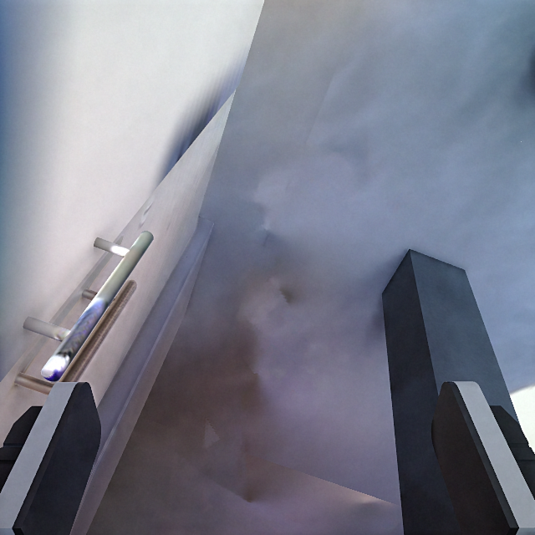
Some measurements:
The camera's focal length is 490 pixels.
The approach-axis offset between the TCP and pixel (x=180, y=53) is 355 millimetres.
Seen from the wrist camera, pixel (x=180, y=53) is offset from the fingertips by 73 millimetres to the left.
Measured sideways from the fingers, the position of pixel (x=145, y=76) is 85 millimetres to the left.
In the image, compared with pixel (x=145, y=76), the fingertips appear lower.
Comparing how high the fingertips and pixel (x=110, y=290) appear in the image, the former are lower.
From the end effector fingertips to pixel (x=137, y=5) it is 249 millimetres.
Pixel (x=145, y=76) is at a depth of 346 millimetres.
